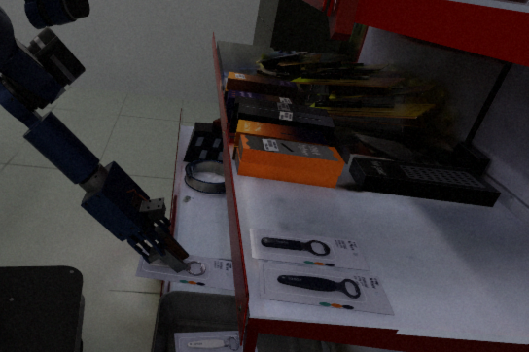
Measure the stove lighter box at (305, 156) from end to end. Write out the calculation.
Actual span ≈ 18.8 cm
Endpoints: (238, 147), (345, 162)
Span in pixels = √((345 - 238)² + (162 - 147)²) = 108 px
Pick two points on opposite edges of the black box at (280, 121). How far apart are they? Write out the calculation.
Actual span ≈ 19.8 cm
Endpoints: (237, 115), (334, 130)
Span in pixels = √((334 - 237)² + (130 - 115)²) = 98 px
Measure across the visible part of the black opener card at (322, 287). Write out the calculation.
Actual span ≈ 16.2 cm
Endpoints: (258, 279), (386, 295)
Span in pixels = √((386 - 258)² + (295 - 279)²) = 129 px
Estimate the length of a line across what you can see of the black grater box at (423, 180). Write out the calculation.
Actual span ≈ 26.8 cm
Endpoints: (349, 171), (497, 190)
Span in pixels = √((497 - 349)² + (190 - 171)²) = 149 px
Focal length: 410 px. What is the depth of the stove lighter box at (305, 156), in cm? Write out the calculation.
Distance from the camera = focal length · actual span / span in pixels = 410 · 18.8 / 108 = 71.4 cm
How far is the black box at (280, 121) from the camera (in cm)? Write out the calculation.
Distance from the camera = focal length · actual span / span in pixels = 410 · 19.8 / 98 = 82.8 cm
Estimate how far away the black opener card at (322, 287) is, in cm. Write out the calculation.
Distance from the camera = focal length · actual span / span in pixels = 410 · 16.2 / 129 = 51.5 cm
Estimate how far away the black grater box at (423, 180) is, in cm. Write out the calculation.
Distance from the camera = focal length · actual span / span in pixels = 410 · 26.8 / 149 = 73.7 cm
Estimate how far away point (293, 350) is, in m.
0.818
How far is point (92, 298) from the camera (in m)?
1.725
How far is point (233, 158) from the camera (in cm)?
78.3
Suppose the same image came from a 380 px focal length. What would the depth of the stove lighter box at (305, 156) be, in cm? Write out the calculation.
Distance from the camera = focal length · actual span / span in pixels = 380 · 18.8 / 108 = 66.1 cm
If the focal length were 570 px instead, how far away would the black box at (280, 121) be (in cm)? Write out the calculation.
Distance from the camera = focal length · actual span / span in pixels = 570 · 19.8 / 98 = 115.2 cm
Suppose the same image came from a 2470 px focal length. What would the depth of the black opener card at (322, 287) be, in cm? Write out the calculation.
Distance from the camera = focal length · actual span / span in pixels = 2470 · 16.2 / 129 = 310.2 cm
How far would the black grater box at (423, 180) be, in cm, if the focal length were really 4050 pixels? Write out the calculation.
Distance from the camera = focal length · actual span / span in pixels = 4050 · 26.8 / 149 = 728.5 cm
